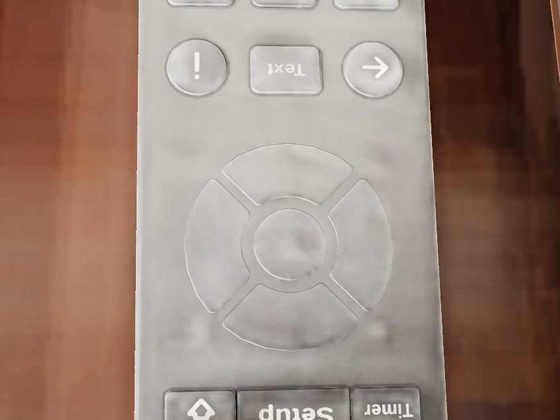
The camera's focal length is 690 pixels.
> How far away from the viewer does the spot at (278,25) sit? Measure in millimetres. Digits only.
107
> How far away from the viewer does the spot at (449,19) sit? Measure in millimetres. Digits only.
153
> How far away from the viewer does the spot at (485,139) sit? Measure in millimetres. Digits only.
148
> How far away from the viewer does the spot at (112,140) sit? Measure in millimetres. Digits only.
142
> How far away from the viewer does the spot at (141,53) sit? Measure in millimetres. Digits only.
105
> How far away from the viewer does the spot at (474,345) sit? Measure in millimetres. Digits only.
138
